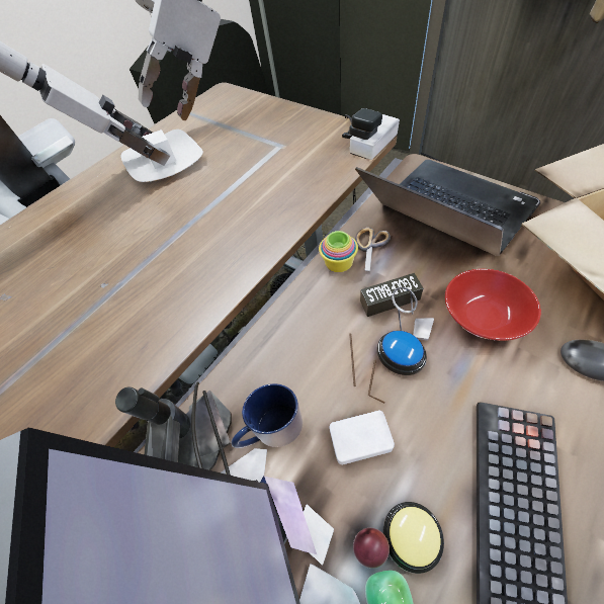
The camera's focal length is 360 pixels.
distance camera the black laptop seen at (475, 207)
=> From where the picture was taken, the black laptop seen at (475, 207) is about 87.8 cm away.
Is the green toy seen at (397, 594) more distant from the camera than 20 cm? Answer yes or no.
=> yes
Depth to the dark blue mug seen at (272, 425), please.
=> From where the picture was taken, the dark blue mug seen at (272, 425) is about 63.1 cm away.
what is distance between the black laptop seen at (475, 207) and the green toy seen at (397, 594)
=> Measured point to point, the black laptop seen at (475, 207) and the green toy seen at (397, 594) are 80.2 cm apart.
